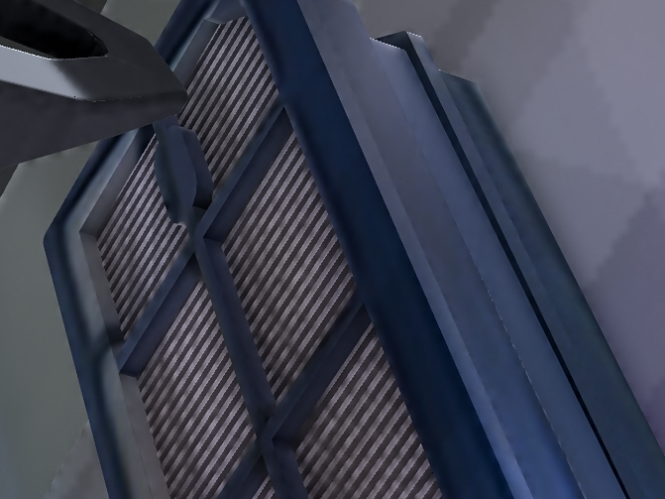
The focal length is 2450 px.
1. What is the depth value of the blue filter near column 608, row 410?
15.4 inches
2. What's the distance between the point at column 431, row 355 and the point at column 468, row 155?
3.2 inches
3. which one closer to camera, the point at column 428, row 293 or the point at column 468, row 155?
the point at column 428, row 293
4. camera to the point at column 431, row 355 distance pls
13.9 inches
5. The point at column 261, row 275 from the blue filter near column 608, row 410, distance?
2.5 inches
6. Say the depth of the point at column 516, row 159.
17.6 inches
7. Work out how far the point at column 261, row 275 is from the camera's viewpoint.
16.2 inches
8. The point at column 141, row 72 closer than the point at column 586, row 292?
yes
